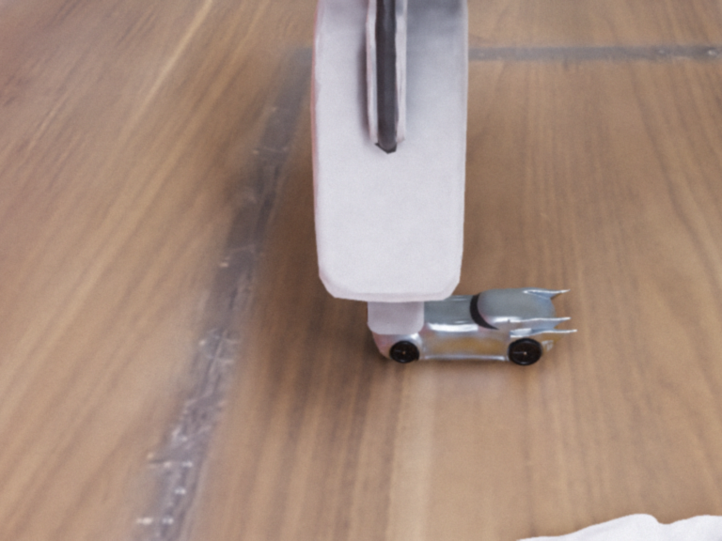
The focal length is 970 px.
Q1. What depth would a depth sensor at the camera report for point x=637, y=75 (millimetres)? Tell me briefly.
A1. Around 556 millimetres.

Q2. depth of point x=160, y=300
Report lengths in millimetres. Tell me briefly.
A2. Depth: 414 millimetres.

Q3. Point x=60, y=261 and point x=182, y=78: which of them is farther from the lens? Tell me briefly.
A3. point x=182, y=78

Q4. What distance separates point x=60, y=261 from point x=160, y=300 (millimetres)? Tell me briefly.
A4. Looks like 59 millimetres.

